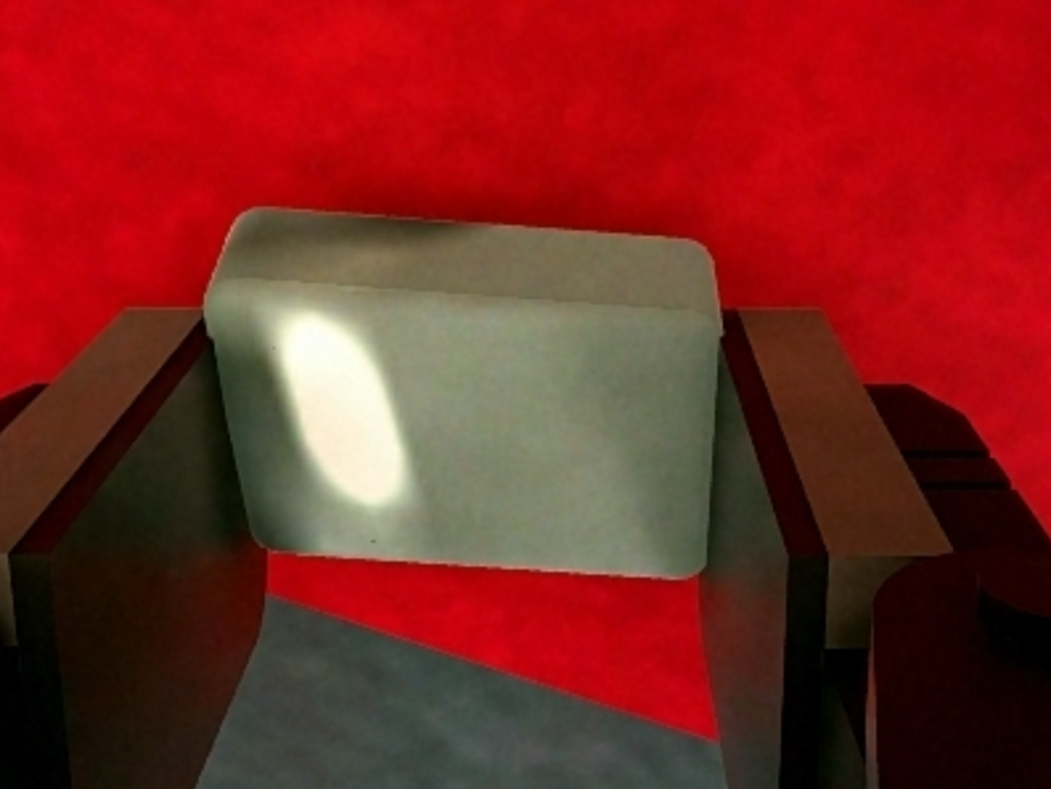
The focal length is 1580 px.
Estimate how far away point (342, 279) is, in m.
0.088
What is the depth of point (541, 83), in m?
0.104
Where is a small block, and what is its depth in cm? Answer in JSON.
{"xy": [475, 337], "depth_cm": 8.8}
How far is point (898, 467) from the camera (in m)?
0.070
